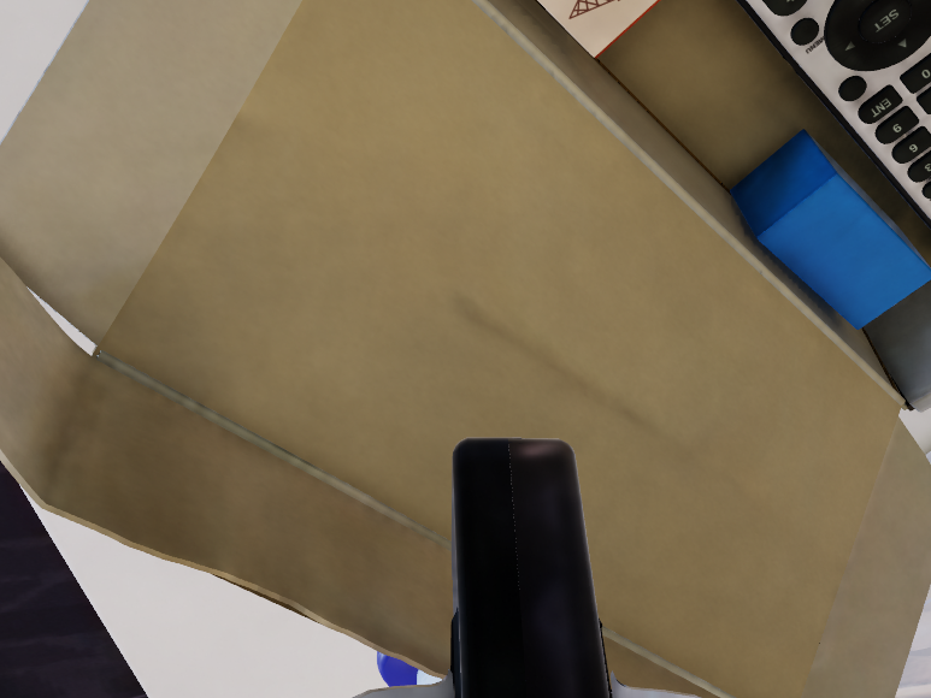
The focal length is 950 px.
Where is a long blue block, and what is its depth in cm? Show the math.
Pixel: (852, 236)
Opposite edges: (761, 163), (895, 304)
Apparent span = sqrt((895 - 761)**2 + (304 - 163)**2) = 195 px
Real span ~ 6.5 cm
Distance from the camera = focal length * real span / apparent span = 950 * 6.5 / 195 = 31.7 cm
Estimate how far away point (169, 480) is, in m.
0.181
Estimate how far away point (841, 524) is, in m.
0.311
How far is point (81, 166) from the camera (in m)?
0.183
